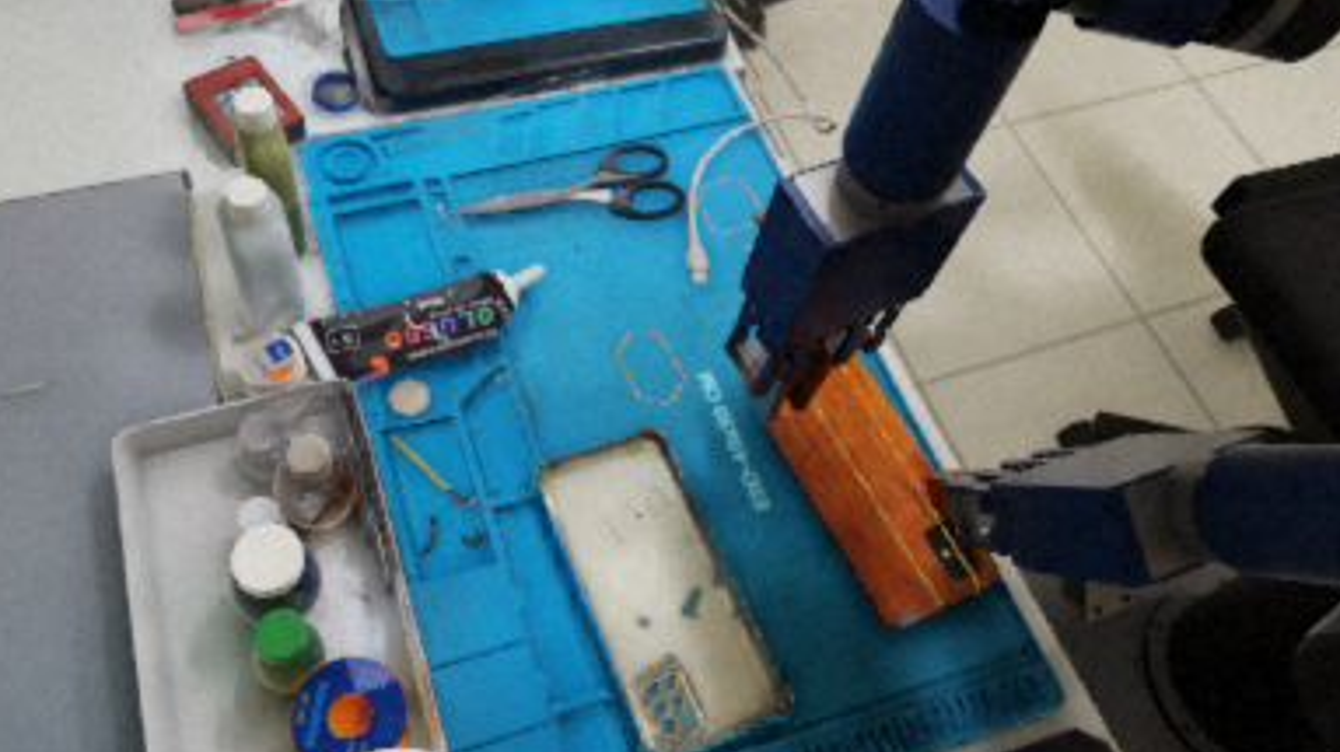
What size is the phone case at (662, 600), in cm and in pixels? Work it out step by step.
Physical size ≈ 16.8 cm
Endpoints: (598, 446), (723, 745)
Size in pixels = √((723 - 598)² + (745 - 446)²) = 324 px
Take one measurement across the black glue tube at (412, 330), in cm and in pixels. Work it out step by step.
Physical size ≈ 12.4 cm
Endpoints: (311, 359), (517, 301)
Size in pixels = √((517 - 311)² + (359 - 301)²) = 214 px
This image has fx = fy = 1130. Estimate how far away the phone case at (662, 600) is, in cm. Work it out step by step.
Depth = focal length × physical size / size in pixels = 1130 × 16.8 / 324 = 58.6 cm
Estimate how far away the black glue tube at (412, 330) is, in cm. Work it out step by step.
Depth = focal length × physical size / size in pixels = 1130 × 12.4 / 214 = 65.5 cm
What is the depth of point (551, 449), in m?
0.64
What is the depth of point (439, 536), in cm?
60.9
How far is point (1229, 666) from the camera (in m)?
0.95
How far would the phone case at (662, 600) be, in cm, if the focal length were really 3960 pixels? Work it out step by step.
Depth = focal length × physical size / size in pixels = 3960 × 16.8 / 324 = 205.3 cm
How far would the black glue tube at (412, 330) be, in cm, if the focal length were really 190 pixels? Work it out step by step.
Depth = focal length × physical size / size in pixels = 190 × 12.4 / 214 = 11.0 cm
